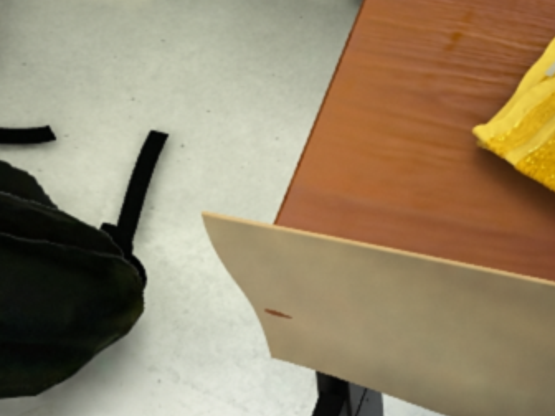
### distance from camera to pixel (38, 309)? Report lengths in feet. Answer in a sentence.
From the viewpoint of this photo, pixel (38, 309) is 9.0 feet away.

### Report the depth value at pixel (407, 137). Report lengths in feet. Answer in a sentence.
The depth of pixel (407, 137) is 6.6 feet.

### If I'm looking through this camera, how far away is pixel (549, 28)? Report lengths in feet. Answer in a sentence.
Pixel (549, 28) lies at roughly 6.8 feet from the camera.

